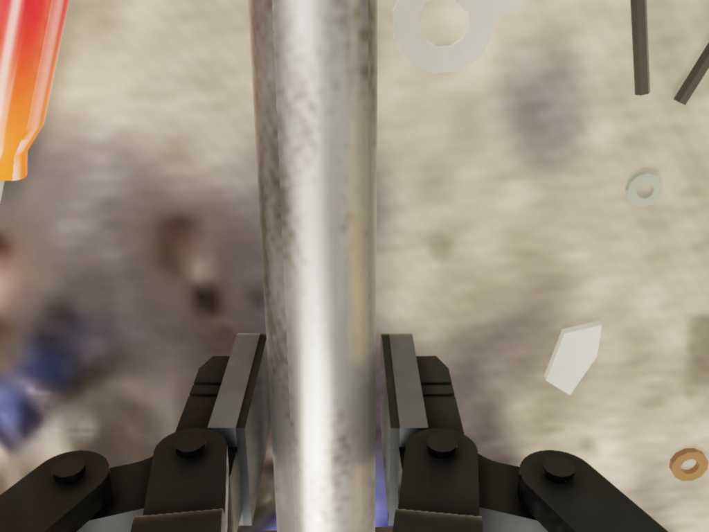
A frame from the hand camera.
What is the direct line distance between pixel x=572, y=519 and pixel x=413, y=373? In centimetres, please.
4.6 centimetres.
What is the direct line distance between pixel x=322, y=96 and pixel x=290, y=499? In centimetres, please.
8.3 centimetres.
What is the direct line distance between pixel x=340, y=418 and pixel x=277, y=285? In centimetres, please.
2.9 centimetres.
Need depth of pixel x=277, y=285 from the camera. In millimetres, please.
140 millimetres.
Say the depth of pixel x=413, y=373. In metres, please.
0.150 metres.
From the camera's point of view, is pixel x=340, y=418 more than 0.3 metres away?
Nope.
